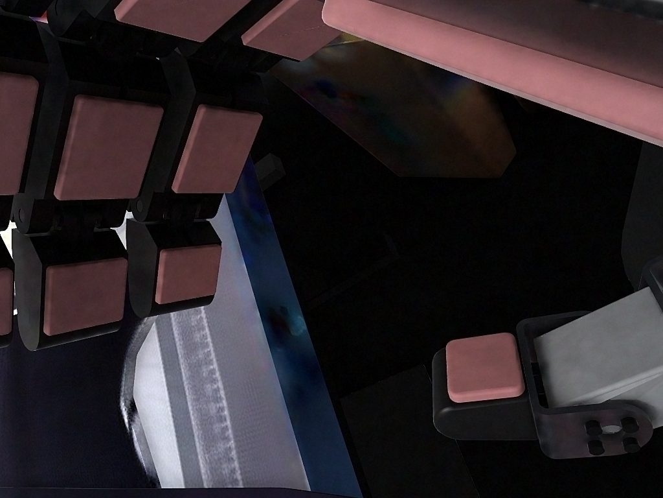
**What's the z-distance of the surface at 601,397 from the camera?
Options: 13.2 cm | 6.2 cm**
13.2 cm

**Could you tell me how far apart the surface at 167,284 and the surface at 601,397 really are?
Options: 6.7 cm | 13.1 cm**
13.1 cm

**Is the camera more than 30 cm away from the surface at 230,32?
Options: Yes | No**
No

**Could you estimate how far the surface at 167,284 is from the camera?
Options: 29.7 cm | 17.3 cm | 5.9 cm | 10.1 cm**
17.3 cm

